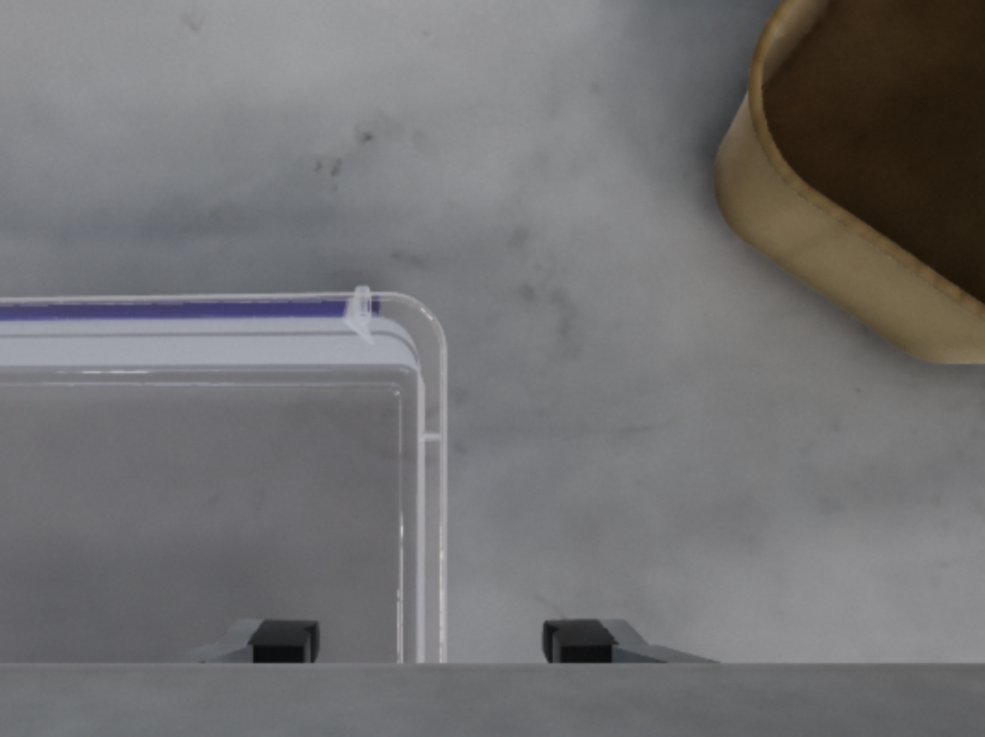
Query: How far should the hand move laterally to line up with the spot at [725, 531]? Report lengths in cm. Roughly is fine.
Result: right: 9 cm
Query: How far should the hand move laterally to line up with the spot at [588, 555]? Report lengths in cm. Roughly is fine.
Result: right: 5 cm
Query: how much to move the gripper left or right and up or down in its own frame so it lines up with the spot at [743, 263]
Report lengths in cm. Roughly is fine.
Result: right: 9 cm, up: 9 cm
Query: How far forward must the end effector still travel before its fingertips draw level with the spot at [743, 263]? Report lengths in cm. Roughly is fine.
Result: 7 cm
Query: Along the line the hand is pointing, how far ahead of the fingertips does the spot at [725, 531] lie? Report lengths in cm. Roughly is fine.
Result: 7 cm
